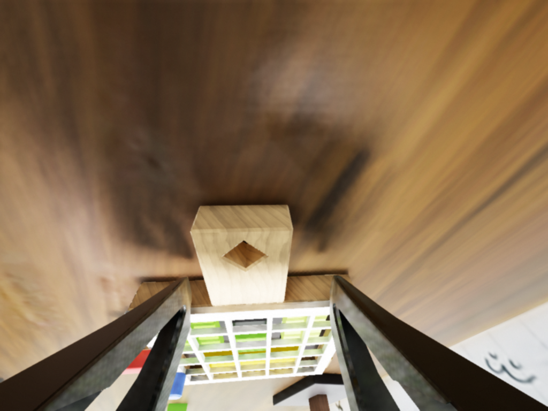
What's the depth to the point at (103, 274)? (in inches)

About 4.5in

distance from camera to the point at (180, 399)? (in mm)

About 292mm

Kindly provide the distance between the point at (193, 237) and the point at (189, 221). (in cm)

About 2.0cm

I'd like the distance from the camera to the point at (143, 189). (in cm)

About 8.3cm

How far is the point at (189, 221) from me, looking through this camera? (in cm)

About 9.5cm

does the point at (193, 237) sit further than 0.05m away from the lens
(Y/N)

Y

